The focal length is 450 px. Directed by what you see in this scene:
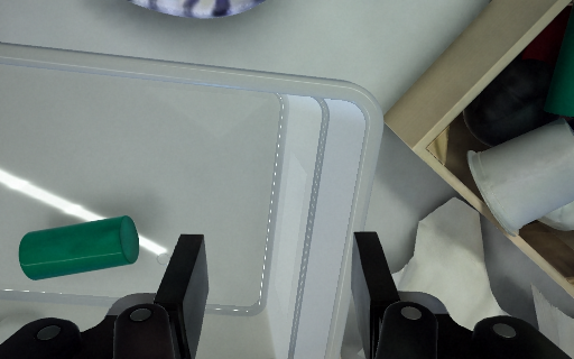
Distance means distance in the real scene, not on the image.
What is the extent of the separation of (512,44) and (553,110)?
0.038 meters

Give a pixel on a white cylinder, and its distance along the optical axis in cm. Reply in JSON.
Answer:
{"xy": [517, 193], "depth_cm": 21.4}

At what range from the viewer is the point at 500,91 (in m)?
0.219

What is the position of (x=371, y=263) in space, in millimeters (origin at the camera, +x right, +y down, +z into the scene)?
(24, 24, 128)

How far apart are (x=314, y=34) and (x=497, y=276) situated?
0.678ft

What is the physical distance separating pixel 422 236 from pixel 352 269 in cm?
15.7

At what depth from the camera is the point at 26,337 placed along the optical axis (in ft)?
0.316

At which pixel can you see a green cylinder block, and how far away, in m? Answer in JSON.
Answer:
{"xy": [75, 249], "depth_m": 0.258}

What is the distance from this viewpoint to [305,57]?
0.256 meters

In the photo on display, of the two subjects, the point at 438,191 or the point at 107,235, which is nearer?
the point at 107,235

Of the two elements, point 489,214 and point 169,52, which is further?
point 169,52

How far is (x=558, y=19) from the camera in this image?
210 mm

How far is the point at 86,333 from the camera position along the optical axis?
105 mm

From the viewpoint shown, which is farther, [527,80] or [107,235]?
[107,235]

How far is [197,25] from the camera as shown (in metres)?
0.248

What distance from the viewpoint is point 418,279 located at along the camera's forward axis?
0.287 metres

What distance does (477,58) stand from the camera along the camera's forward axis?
0.217 metres

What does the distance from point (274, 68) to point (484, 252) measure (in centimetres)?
18.7

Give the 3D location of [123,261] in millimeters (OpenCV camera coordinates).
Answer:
(-95, 48, 263)
